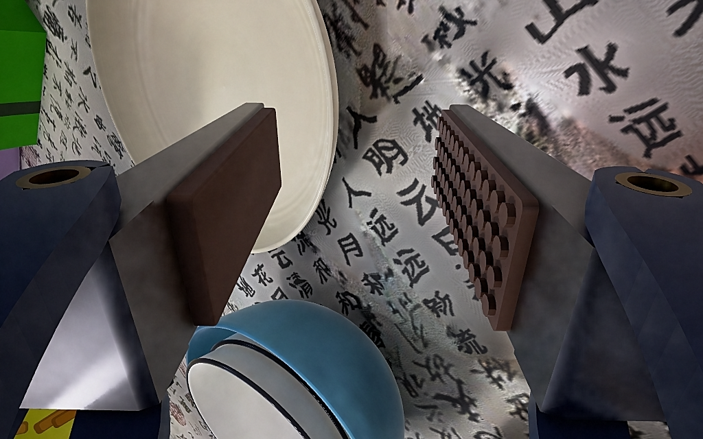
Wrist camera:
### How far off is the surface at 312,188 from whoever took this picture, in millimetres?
Roughly 215 mm.

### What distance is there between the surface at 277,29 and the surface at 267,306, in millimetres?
Roughly 147 mm.

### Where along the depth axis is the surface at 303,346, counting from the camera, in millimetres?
Roughly 194 mm.

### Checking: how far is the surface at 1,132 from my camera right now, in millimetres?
Roughly 412 mm.

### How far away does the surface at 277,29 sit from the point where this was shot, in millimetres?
Roughly 197 mm.

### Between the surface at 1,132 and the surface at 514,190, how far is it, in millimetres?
Roughly 532 mm.

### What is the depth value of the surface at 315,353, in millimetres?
Roughly 192 mm.

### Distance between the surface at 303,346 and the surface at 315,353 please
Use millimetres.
Roughly 7 mm.

